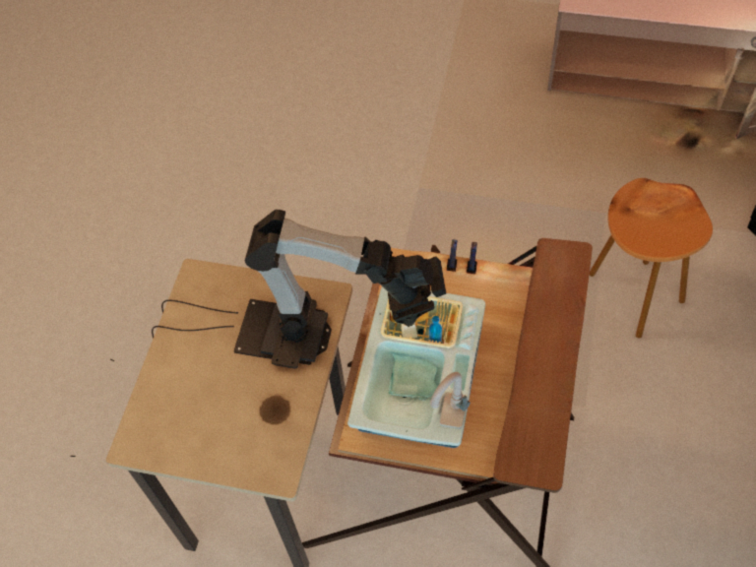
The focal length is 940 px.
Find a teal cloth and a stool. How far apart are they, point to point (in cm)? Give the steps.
Teal cloth: pixel (409, 370), depth ~ 226.1 cm
Stool: pixel (639, 231), depth ~ 285.7 cm
Gap across the image ~ 80.7 cm
Depth gap = 285.7 - 226.1 = 59.6 cm
Total distance = sqrt(gap across the image**2 + depth gap**2) = sqrt(80.7**2 + 59.6**2) = 100.3 cm
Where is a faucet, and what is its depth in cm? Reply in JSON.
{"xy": [451, 413], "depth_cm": 213.2}
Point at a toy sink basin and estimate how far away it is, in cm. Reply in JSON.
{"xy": [421, 424], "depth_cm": 219.4}
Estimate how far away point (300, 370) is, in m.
2.345
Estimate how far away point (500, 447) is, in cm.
207.9
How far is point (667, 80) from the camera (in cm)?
364.8
